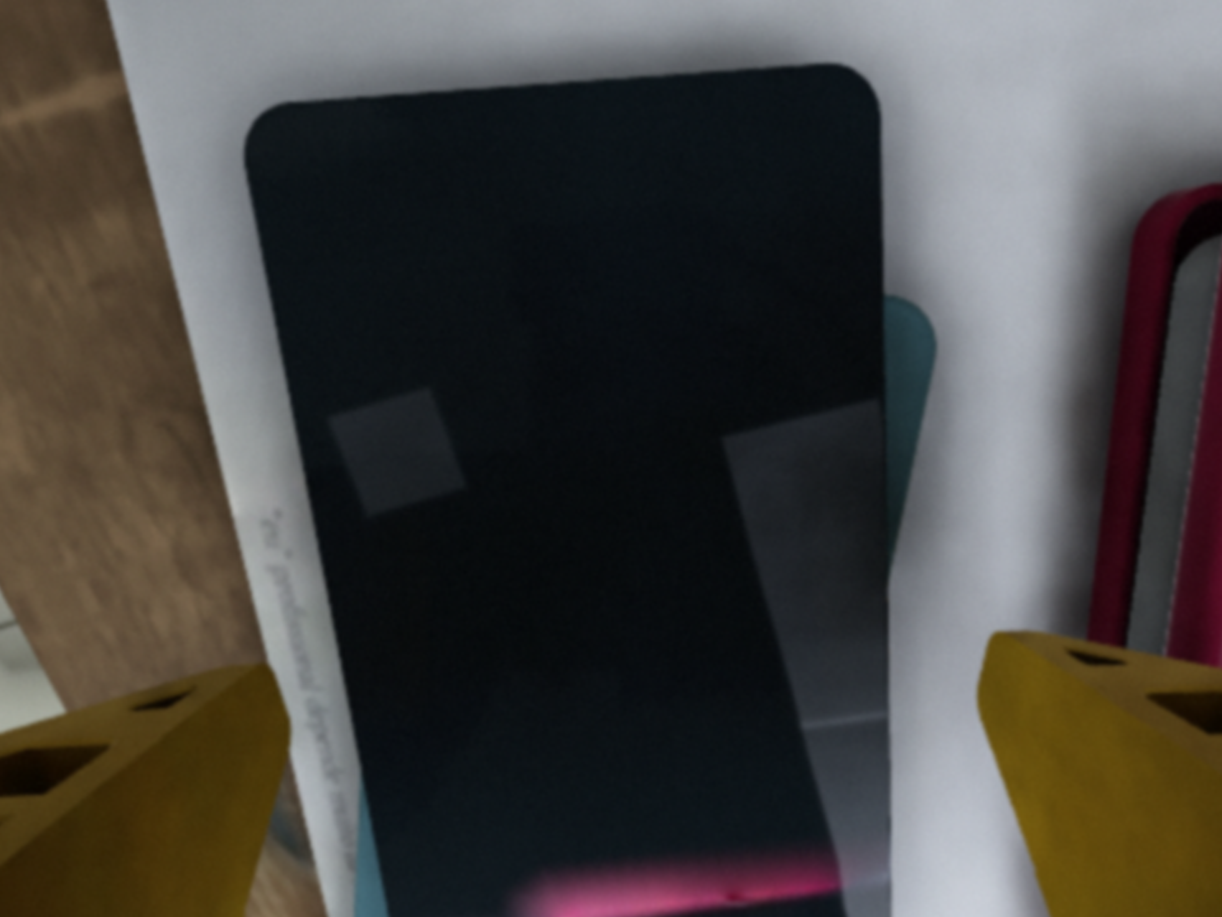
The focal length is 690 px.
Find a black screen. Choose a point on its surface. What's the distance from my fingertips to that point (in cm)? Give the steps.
Where the fingertips would meet: pixel (637, 671), depth ≈ 9.4 cm
Black screen: pixel (614, 785), depth ≈ 10.6 cm
Ahead = object depth − fingertip depth = 10.6 − 9.4 = 1.2 cm
Right of the fingertips ≈ -0.4 cm
Down from the fingertips ≈ 2.1 cm
Distance = √(ahead² + right² + down²) = √(1.2² + (-0.4)² + 2.1²) = 2.5 cm
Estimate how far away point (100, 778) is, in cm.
6.2
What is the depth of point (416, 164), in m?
0.087
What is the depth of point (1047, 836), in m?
0.082
